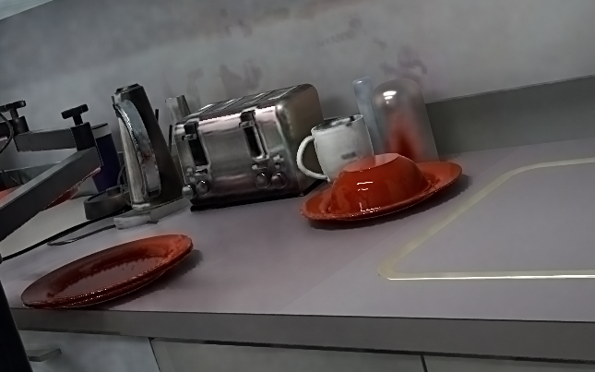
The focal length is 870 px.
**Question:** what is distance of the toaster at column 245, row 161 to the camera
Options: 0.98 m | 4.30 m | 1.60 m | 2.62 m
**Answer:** 1.60 m

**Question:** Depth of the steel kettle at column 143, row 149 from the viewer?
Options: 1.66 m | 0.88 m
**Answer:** 1.66 m

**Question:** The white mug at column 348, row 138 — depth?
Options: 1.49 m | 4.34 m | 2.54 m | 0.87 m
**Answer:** 1.49 m

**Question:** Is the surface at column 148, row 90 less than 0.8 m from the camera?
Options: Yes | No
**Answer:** No

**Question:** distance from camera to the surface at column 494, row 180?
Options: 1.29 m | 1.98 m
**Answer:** 1.29 m

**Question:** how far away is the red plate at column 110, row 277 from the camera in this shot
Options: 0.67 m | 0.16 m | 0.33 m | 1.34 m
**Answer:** 1.34 m

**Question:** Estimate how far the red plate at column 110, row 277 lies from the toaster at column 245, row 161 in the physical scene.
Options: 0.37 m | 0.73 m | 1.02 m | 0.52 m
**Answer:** 0.37 m

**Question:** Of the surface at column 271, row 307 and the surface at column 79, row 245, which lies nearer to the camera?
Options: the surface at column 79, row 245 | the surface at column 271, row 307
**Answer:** the surface at column 271, row 307

